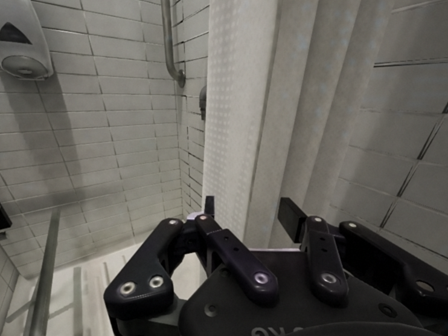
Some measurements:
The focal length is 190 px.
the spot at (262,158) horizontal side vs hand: Right
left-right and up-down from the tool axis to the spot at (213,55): Left by 2.7 centimetres and up by 14.2 centimetres
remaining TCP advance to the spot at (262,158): 10.0 centimetres
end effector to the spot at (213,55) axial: 11.2 centimetres
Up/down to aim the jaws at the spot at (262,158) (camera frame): Up
